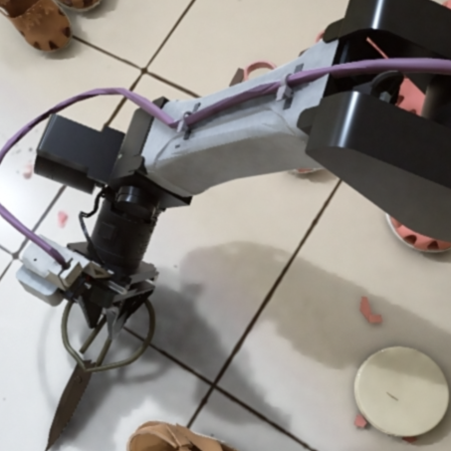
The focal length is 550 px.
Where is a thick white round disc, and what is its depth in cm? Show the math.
Position in the image: (410, 394)
Edge pixels: (370, 423), (432, 361)
Apparent span = √((432 − 370)² + (423 − 361)²) = 88 px
True span ≈ 9.3 cm
Distance = focal length × true span / apparent span = 550 × 9.3 / 88 = 58.1 cm
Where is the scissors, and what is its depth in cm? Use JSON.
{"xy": [75, 384], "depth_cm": 62.4}
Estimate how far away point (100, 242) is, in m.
0.530
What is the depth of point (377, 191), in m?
0.284
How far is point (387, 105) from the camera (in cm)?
25.6
